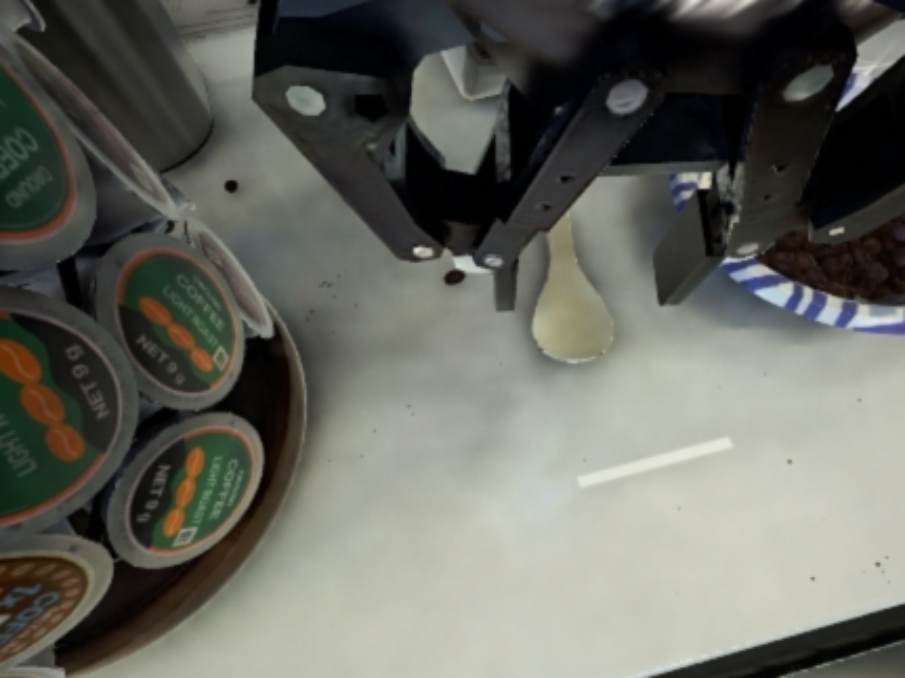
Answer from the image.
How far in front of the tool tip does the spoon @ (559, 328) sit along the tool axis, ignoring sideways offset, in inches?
1.9 inches
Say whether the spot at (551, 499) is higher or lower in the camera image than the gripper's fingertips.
lower
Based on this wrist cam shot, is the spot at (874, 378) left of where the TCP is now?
no
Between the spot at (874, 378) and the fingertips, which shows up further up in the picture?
the fingertips
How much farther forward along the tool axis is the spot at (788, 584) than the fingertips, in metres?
0.030 metres
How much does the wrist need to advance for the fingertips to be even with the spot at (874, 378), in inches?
1.7 inches
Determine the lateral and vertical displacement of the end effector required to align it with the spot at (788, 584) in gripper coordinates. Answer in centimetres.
right 7.6 centimetres; down 10.9 centimetres
